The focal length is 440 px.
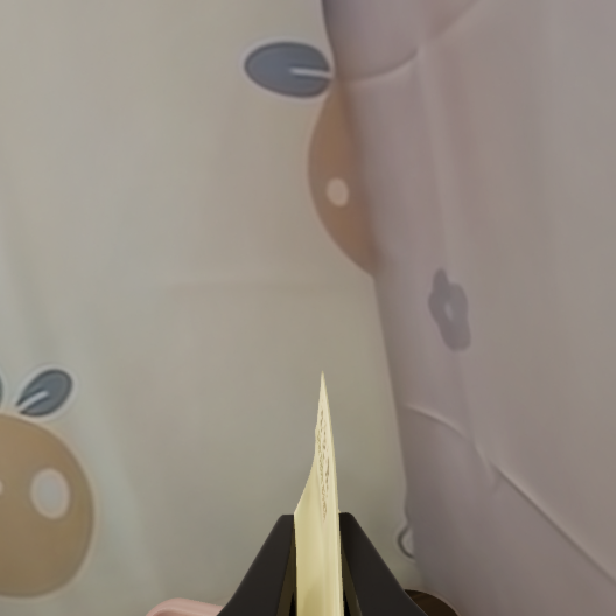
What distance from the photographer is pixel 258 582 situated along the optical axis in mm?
69

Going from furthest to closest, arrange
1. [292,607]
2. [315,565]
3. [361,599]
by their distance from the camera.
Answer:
[315,565] > [292,607] > [361,599]

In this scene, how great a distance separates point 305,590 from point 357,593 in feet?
0.157

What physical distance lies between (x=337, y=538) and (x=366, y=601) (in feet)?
0.038

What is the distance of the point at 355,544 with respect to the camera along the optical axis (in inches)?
3.18

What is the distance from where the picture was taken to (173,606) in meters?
0.270

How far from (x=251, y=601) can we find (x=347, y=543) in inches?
0.94

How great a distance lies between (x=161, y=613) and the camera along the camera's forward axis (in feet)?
0.881

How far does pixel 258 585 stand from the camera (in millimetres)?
68

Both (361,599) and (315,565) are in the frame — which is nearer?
(361,599)

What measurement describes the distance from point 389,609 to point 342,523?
0.030 m

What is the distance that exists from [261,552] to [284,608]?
0.038 feet

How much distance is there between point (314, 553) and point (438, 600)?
0.305 m

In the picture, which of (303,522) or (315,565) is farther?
(303,522)

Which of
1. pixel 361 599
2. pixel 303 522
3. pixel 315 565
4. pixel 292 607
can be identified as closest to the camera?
pixel 361 599

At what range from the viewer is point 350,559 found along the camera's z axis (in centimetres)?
7.5

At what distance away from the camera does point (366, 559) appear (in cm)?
7.5

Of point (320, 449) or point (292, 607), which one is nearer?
point (292, 607)

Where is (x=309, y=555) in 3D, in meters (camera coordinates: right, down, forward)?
(0.000, 0.068, 0.114)

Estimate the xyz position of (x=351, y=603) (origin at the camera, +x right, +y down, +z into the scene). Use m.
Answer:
(0.007, 0.051, 0.072)

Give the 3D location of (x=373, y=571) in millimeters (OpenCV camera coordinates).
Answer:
(11, 45, 71)

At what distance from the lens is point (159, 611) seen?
0.268 m

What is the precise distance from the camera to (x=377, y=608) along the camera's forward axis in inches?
2.41
